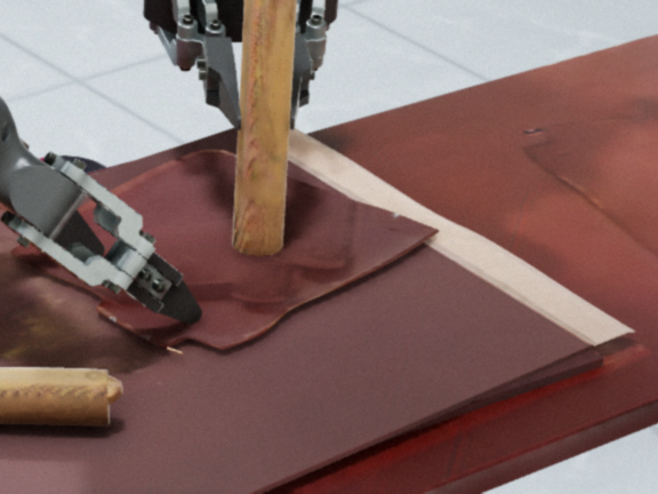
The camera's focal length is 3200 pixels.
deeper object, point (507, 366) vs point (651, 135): point (651, 135)
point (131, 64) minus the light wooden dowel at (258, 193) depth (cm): 190
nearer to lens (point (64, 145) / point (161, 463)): point (161, 463)
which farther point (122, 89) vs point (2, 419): point (122, 89)
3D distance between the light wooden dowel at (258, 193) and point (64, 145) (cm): 173
